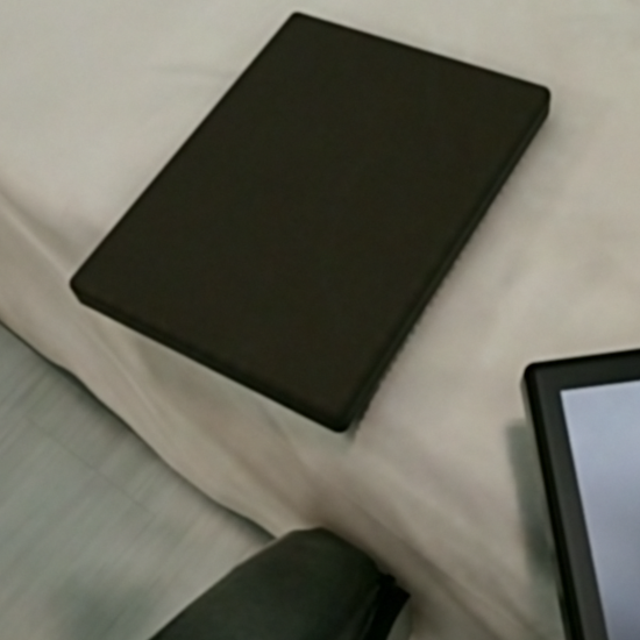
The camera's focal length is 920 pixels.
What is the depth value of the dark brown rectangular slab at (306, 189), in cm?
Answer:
About 42.9 cm.
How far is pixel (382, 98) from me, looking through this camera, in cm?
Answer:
About 45.3 cm.
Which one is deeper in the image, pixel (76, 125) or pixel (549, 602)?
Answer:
Pixel (76, 125).
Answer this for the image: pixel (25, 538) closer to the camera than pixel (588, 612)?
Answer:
Nope.
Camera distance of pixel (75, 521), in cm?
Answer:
About 86.7 cm.
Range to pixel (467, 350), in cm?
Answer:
About 39.9 cm.
